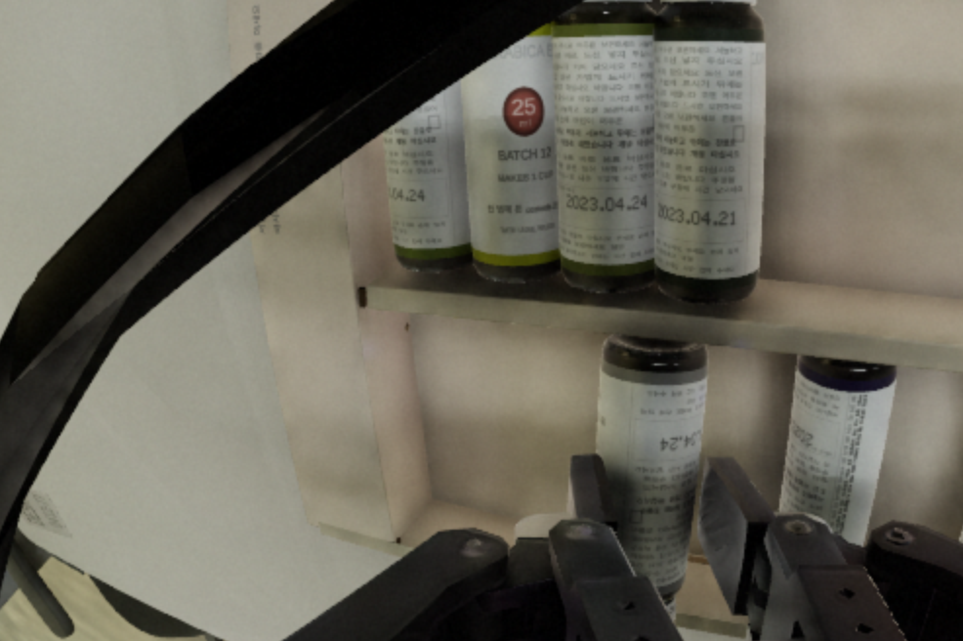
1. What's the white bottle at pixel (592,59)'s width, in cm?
2.1 cm.
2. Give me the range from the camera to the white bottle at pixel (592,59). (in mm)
146 mm.
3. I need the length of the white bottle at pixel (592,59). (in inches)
2.5 in.
